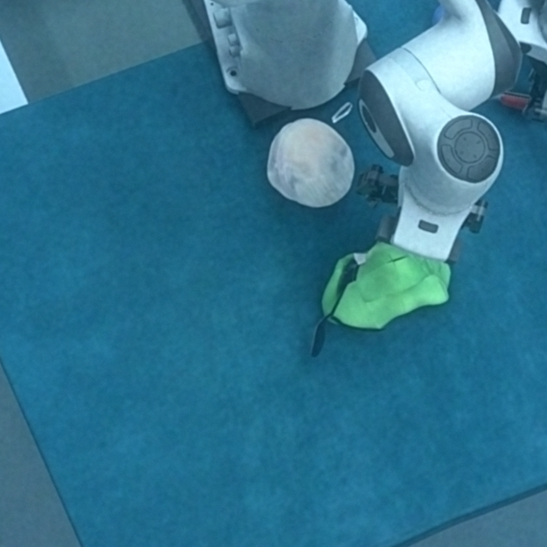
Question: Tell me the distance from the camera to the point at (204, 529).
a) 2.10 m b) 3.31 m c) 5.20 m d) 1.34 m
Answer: b

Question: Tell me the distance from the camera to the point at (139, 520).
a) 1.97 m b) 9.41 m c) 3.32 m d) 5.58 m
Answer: c

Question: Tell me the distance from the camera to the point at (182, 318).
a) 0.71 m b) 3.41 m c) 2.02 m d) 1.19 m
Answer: b

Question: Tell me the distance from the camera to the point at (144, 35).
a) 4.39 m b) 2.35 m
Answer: a

